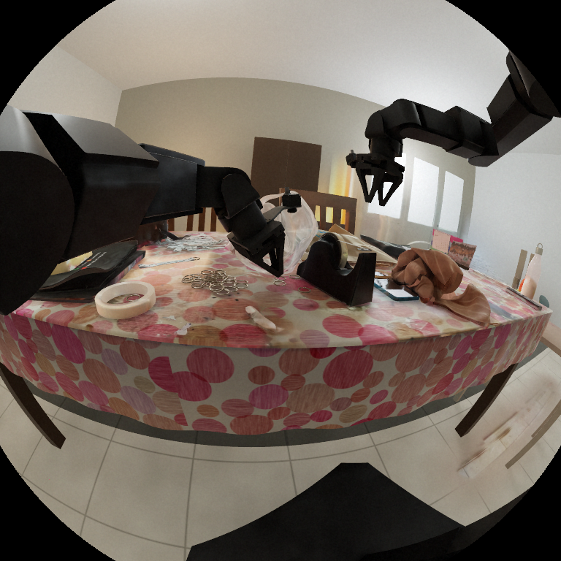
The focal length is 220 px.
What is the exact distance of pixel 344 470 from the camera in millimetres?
471

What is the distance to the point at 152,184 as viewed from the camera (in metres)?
0.143

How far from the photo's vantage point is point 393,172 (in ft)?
1.266

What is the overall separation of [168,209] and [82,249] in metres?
0.107

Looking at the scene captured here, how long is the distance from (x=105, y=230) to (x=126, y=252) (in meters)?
0.410

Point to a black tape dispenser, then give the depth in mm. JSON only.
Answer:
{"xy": [326, 271], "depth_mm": 413}

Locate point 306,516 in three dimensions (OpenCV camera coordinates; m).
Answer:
(0.065, 0.590, 0.335)

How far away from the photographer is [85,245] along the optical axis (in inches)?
4.48

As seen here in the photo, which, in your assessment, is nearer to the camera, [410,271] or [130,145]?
[130,145]

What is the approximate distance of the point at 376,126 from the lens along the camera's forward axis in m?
0.354

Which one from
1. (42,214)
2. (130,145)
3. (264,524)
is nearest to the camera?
(42,214)

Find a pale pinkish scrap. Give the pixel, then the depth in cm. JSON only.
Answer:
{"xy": [264, 323], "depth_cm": 28.4}

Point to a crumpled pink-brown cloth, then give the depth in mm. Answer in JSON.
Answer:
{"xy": [426, 280], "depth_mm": 406}

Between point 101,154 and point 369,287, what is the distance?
396mm

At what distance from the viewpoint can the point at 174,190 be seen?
0.675ft

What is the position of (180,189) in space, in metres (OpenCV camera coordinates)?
(-0.111, -0.100, 0.216)

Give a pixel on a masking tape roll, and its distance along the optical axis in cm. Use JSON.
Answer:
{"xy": [117, 314], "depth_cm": 24.4}

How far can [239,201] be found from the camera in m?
0.292

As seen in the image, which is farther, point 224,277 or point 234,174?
point 224,277

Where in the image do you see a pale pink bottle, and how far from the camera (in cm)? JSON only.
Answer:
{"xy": [534, 267], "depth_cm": 48.0}

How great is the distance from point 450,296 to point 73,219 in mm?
621

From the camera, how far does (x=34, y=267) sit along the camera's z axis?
7.4 centimetres
